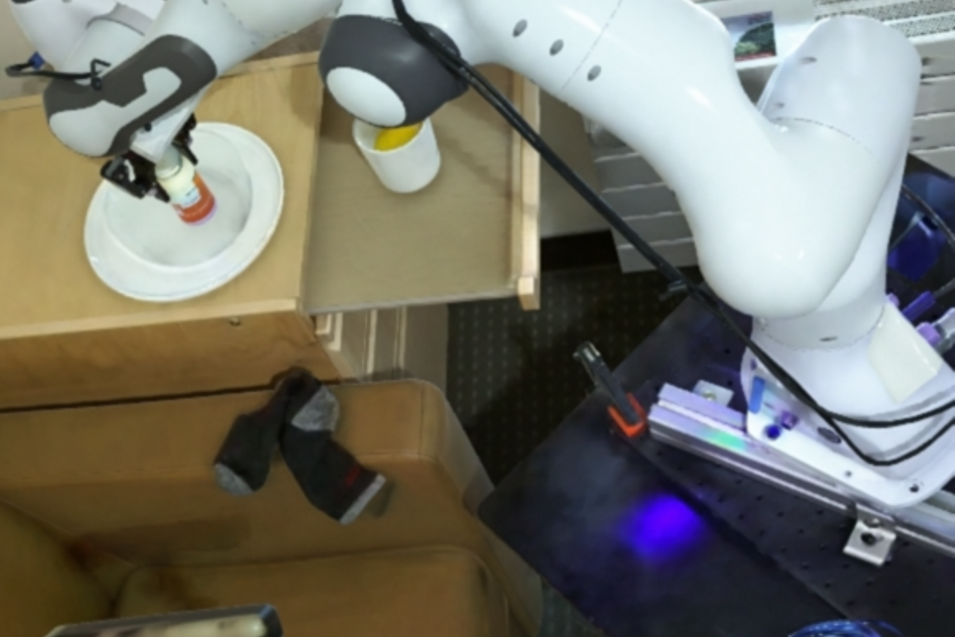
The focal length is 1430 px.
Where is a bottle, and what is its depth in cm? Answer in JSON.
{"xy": [168, 173], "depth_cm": 165.3}
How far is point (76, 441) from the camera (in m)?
1.717
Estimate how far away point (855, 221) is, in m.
1.023
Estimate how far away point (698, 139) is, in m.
1.026
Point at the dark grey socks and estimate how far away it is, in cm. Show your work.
Location: (308, 404)
Opposite edges: (248, 411), (354, 518)
Size in pixels = sqrt((354 - 248)^2 + (518 - 411)^2) = 151 px
Real size: about 17.1 cm
Depth = focal length * real size / size in pixels = 1430 * 17.1 / 151 = 161.9 cm
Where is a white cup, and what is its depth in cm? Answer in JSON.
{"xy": [419, 157], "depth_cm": 169.1}
